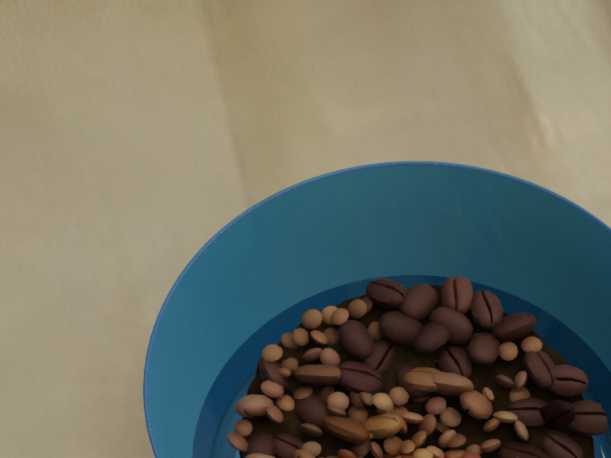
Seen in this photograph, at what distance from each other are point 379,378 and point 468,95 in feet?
0.330

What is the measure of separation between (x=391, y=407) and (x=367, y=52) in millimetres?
119

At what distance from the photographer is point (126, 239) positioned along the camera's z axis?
615 mm

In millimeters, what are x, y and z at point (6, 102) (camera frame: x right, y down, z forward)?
(-79, -33, 643)

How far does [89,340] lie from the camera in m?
0.597

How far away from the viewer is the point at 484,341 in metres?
0.573

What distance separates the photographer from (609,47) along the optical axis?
0.650 meters

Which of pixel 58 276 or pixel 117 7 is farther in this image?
pixel 117 7

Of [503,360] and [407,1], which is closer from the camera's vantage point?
[503,360]

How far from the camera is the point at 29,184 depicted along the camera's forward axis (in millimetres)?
626

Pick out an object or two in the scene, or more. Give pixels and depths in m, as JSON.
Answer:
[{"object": "coffee beans", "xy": [516, 382], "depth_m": 0.571}]

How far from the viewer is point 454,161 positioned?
62.8cm

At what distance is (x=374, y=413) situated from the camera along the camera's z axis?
574 mm

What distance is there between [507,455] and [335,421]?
41 millimetres

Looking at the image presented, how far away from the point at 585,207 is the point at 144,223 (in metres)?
0.112

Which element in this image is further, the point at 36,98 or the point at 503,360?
the point at 36,98

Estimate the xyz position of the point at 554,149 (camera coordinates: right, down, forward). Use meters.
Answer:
(0.064, -0.020, 0.629)

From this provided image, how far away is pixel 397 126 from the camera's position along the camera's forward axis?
2.085ft
